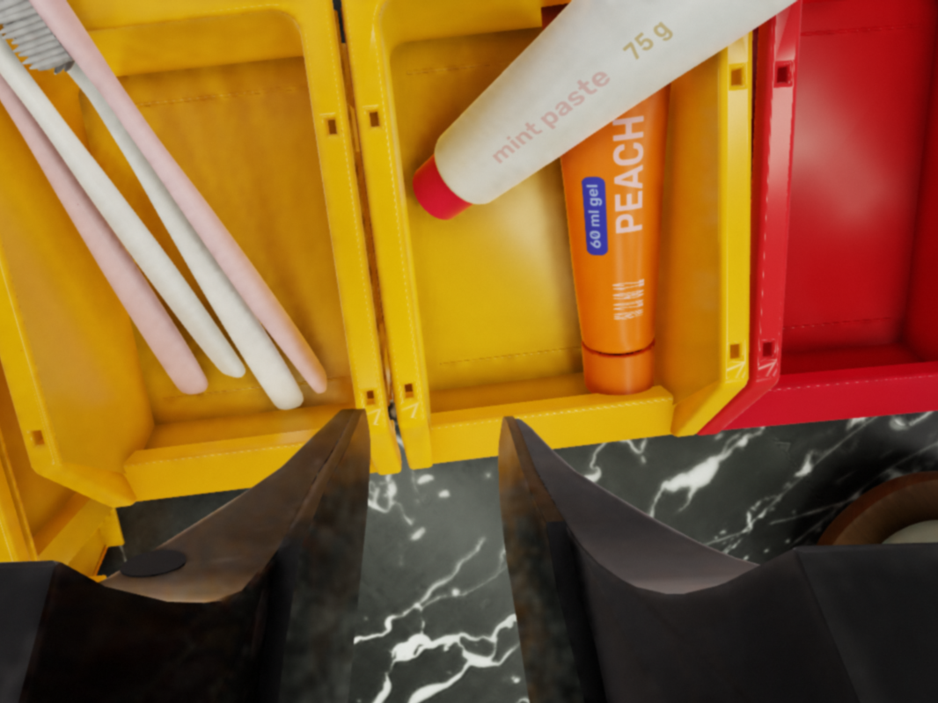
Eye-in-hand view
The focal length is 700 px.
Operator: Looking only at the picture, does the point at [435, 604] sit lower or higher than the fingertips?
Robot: Lower
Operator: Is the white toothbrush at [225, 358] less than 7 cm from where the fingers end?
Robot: No
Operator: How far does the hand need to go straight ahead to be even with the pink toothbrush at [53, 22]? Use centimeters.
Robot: 9.0 cm
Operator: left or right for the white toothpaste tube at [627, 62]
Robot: Right
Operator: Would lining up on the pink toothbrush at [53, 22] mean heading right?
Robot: No
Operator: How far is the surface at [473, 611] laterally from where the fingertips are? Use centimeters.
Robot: Right 1.9 cm
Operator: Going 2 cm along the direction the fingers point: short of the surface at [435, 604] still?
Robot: Yes
